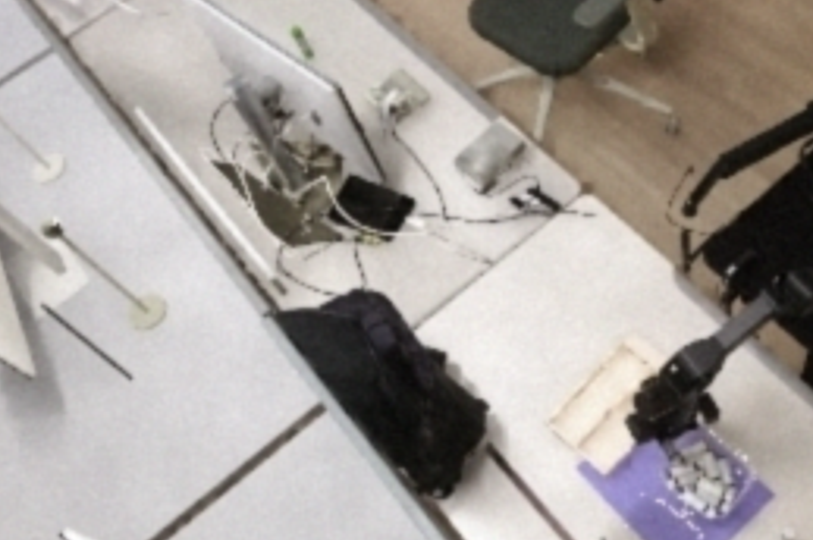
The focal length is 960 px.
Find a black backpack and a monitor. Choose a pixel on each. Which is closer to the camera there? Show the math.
Black backpack: pixel (390, 381), depth ≈ 175.1 cm
Monitor: pixel (255, 61), depth ≈ 235.0 cm
Comparison: 175.1 < 235.0
Closer: black backpack
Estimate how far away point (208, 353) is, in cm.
233.1
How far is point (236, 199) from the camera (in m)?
2.563
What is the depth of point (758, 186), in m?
3.167
